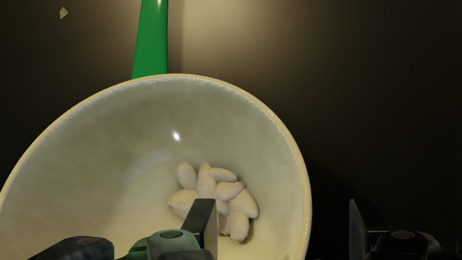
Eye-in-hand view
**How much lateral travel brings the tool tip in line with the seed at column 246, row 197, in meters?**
0.013 left

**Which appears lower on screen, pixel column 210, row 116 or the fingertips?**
the fingertips

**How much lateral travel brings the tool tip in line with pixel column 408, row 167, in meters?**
0.053 right

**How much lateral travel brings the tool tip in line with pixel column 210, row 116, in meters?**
0.027 left

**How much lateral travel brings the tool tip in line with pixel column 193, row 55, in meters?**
0.040 left

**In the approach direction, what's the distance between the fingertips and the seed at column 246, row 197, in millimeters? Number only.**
50

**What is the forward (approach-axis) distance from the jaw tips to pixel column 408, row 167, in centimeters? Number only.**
5.7

